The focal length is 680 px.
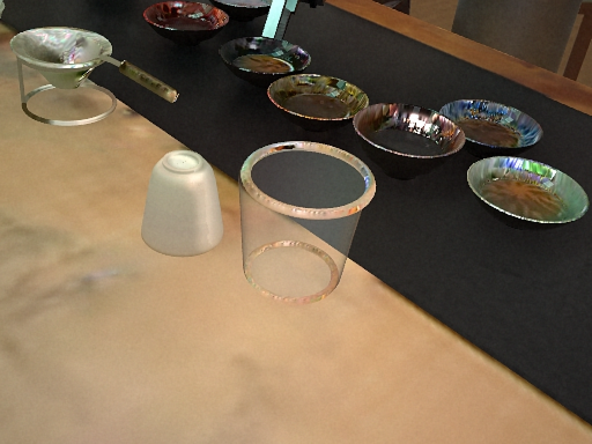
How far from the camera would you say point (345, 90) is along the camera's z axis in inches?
23.40

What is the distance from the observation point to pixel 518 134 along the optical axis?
1.882 ft

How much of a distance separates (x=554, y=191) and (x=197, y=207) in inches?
10.48

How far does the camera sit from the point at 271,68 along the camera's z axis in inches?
24.92

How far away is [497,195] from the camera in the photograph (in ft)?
1.609

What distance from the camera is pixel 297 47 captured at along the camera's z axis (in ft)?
2.134

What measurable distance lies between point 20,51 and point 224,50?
18.7cm

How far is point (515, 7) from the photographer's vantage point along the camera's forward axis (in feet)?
2.831

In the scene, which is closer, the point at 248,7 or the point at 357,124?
the point at 357,124

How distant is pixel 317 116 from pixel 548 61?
0.489m

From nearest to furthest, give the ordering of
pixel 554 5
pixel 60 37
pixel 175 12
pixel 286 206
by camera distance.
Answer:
pixel 286 206
pixel 60 37
pixel 175 12
pixel 554 5

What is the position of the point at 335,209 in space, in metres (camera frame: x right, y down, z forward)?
(0.020, -0.006, 0.348)

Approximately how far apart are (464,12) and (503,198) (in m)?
0.513

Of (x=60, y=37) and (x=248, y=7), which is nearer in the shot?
(x=60, y=37)

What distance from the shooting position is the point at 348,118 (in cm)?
54.0

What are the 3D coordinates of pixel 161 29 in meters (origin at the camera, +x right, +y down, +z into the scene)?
(-0.131, -0.187, 0.660)

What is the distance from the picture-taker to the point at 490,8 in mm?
879
